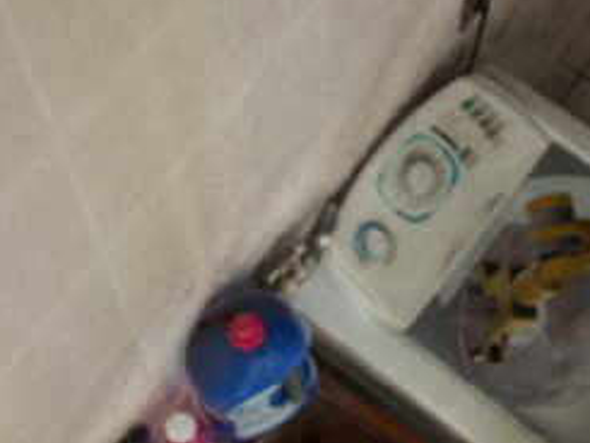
1. For this image, determine the depth of the surface at (391, 280).
~215 centimeters
2. How far apart, point to point, are the large blue detergent jug seen at (232, 410) and the surface at (444, 150)?
~61 centimeters
3. Can you tell me which is farther away, the large blue detergent jug seen at (232, 410) or the surface at (478, 107)?
the surface at (478, 107)
4. What's the depth to the surface at (463, 227)?
~221 centimeters
5. is the camera less than 470 centimeters away from the surface at (465, 434)
Reply YES or NO.
YES
6. Could you estimate how far the surface at (444, 150) is from the camera?
~222 centimeters
7. Give me the range from the camera to the surface at (514, 434).
~210 centimeters
8. Estimate how far from the lens the surface at (446, 145) is.
~222 centimeters
